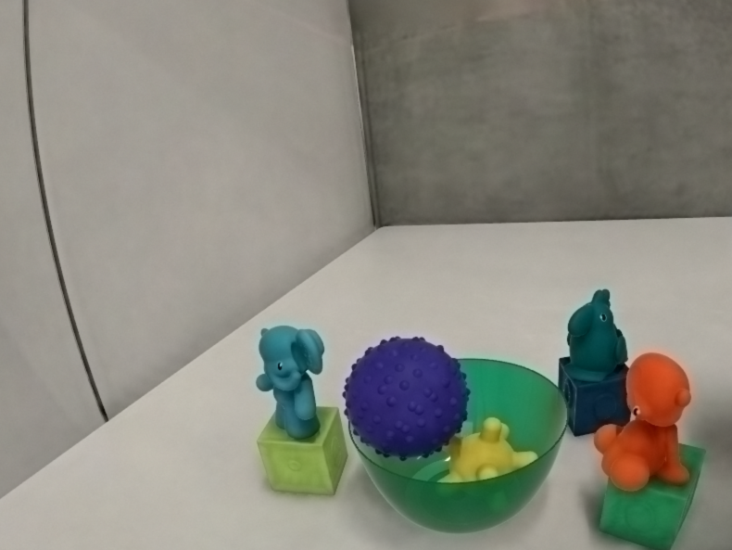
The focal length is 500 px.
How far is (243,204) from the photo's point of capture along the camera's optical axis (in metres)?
0.75

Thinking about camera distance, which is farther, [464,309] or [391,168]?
[391,168]

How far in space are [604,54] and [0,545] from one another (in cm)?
129.2

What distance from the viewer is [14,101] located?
1.243ft

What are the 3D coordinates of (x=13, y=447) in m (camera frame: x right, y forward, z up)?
(-0.344, 0.387, -0.176)

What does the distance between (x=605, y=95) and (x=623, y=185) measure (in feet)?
0.69

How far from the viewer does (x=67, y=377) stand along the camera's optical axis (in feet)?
1.50

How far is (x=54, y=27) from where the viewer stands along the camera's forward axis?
40.4 centimetres

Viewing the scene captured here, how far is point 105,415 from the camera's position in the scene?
0.50 metres

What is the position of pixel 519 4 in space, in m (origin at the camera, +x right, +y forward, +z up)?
(0.347, 0.987, 0.616)

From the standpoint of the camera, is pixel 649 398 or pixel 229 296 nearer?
pixel 649 398

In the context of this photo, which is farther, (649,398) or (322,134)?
(322,134)

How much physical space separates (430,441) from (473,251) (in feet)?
2.35

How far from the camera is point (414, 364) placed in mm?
303

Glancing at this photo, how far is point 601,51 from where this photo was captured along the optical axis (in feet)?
3.13

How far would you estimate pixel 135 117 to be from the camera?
21.01 inches

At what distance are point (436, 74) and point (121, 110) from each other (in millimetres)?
809
